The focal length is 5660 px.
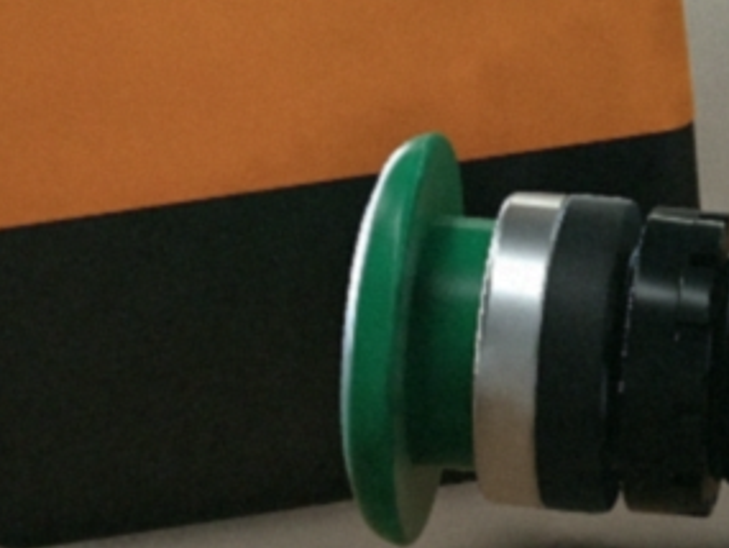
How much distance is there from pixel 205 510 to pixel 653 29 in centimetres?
6.6

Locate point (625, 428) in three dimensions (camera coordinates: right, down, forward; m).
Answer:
(0.024, 0.014, 0.513)

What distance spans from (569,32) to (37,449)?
0.222 ft

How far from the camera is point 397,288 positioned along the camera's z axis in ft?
1.675

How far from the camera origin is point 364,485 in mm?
517

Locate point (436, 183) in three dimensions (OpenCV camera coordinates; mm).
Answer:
(7, -8, 526)

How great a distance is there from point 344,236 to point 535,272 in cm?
5.6

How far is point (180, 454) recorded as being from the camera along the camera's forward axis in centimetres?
57.1

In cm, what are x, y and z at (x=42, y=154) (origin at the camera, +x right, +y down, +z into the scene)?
(-3.2, -1.2, 56.0)

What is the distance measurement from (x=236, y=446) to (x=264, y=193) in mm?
26

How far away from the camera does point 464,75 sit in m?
0.565

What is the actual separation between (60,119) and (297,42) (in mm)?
25

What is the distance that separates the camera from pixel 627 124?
569mm

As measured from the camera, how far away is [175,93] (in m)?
0.561

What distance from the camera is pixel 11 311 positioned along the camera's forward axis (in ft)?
1.850

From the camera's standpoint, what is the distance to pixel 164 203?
0.564m

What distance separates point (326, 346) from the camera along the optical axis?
1.871ft
